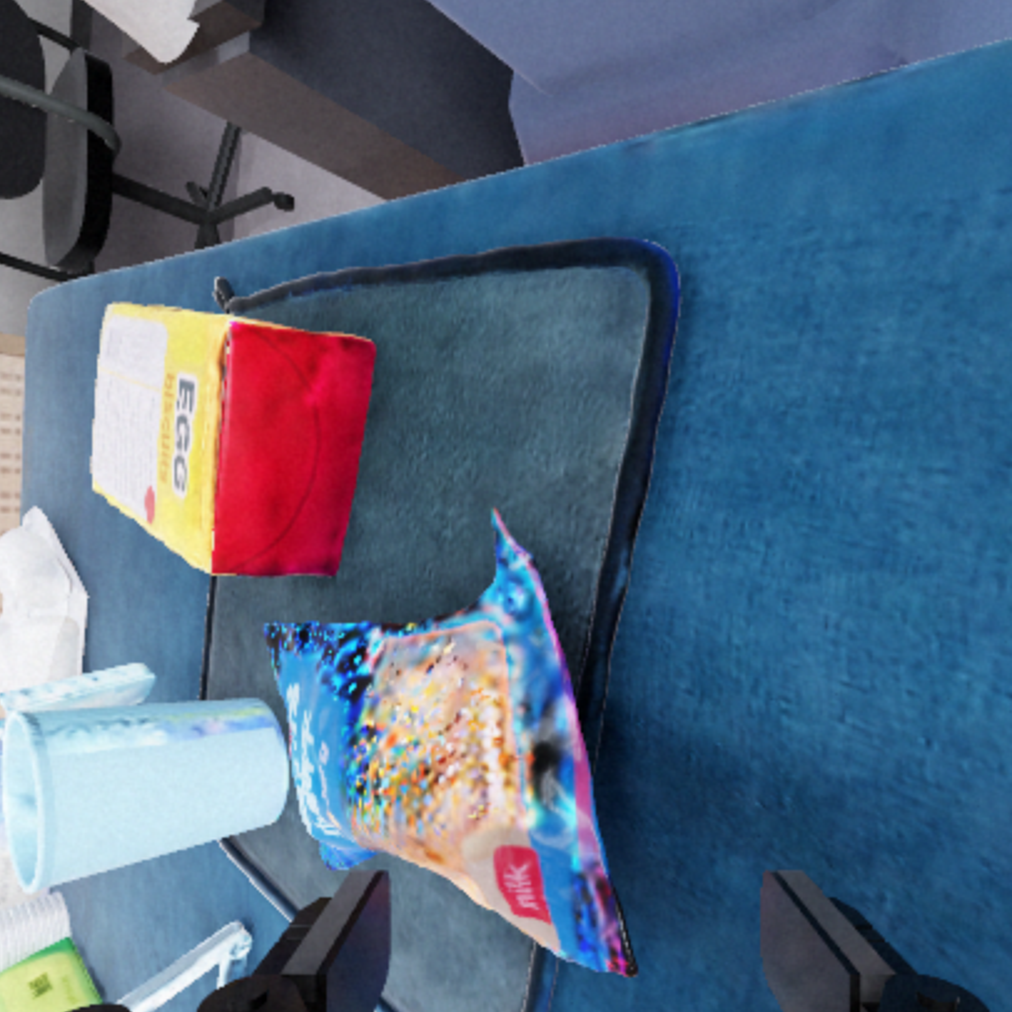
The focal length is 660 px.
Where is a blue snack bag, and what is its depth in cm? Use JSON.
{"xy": [472, 694], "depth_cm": 18.9}
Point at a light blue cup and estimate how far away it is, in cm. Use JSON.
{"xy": [175, 793], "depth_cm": 28.8}
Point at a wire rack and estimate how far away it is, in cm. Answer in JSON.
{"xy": [190, 965], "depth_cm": 35.2}
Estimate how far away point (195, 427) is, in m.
0.253
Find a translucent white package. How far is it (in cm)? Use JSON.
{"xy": [53, 646], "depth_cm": 56.3}
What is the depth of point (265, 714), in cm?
33.3
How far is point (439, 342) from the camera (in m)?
0.244
